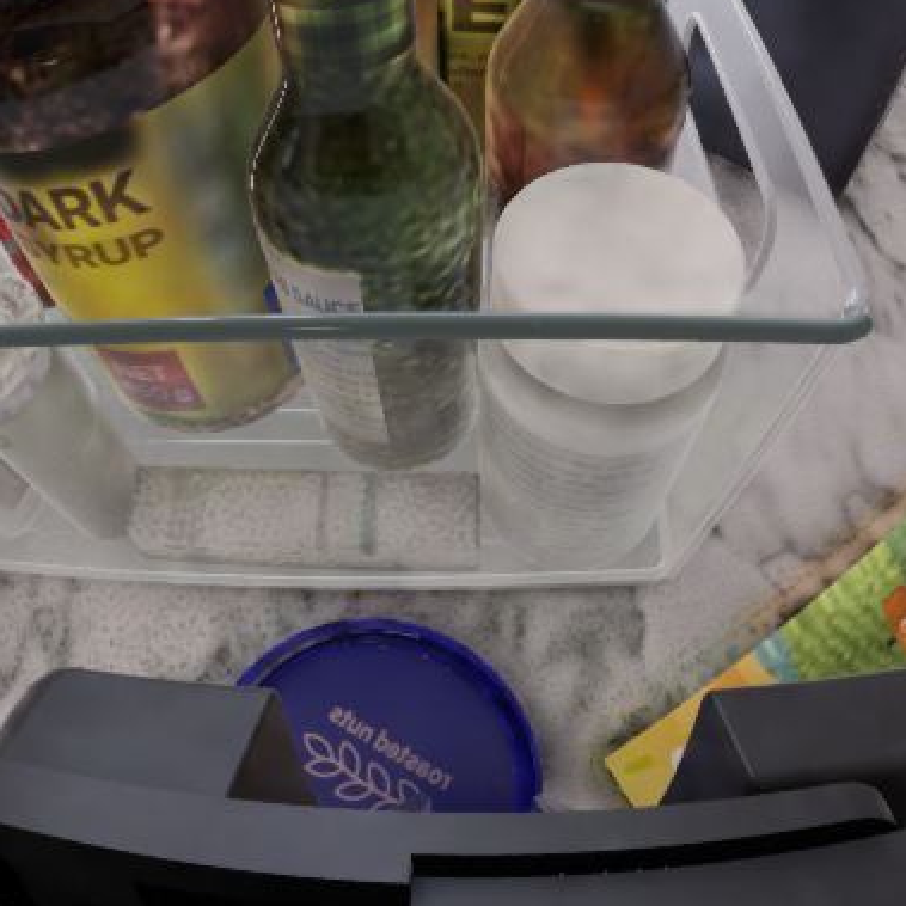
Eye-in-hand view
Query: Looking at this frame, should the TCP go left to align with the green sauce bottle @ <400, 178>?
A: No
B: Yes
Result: B
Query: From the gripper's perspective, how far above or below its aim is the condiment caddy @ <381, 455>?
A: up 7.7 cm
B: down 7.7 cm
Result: A
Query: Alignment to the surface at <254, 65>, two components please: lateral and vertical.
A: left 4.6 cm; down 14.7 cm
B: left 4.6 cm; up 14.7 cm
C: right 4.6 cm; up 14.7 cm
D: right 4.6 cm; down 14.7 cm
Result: B
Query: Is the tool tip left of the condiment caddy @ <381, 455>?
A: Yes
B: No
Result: B
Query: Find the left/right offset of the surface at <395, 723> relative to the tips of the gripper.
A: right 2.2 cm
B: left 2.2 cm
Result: B
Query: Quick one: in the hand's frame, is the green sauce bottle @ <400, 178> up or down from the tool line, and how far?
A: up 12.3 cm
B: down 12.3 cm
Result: A
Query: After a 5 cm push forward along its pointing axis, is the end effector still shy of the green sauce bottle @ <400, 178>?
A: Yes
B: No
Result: B
